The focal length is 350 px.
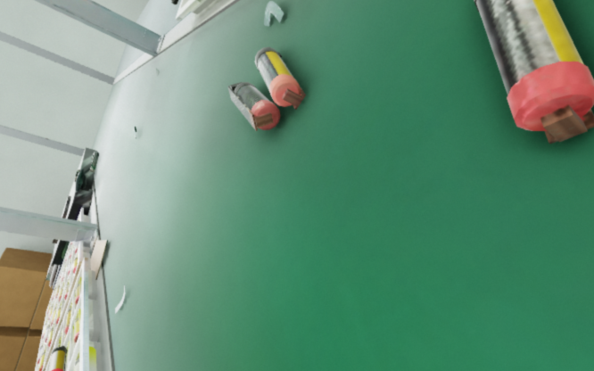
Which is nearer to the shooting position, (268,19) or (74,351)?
(268,19)

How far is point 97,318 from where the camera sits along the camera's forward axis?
0.483 meters

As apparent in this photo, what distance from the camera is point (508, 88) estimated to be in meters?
0.088

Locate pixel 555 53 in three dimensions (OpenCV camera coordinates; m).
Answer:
(0.060, -0.031, 0.080)

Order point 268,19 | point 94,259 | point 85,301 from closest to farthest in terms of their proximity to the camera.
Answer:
point 268,19 → point 85,301 → point 94,259

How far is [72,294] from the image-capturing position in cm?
61.7

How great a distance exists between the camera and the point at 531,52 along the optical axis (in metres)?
0.083

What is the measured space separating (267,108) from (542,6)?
0.478 feet

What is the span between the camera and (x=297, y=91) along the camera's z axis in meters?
0.201

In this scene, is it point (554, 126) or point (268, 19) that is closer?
point (554, 126)

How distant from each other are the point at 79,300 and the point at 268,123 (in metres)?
0.487

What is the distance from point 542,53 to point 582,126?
0.77 inches

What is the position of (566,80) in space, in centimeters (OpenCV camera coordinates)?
(6.0, -2.3, 7.6)

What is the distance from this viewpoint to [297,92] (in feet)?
0.659

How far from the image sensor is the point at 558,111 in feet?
0.263

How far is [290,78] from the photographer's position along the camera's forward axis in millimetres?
196
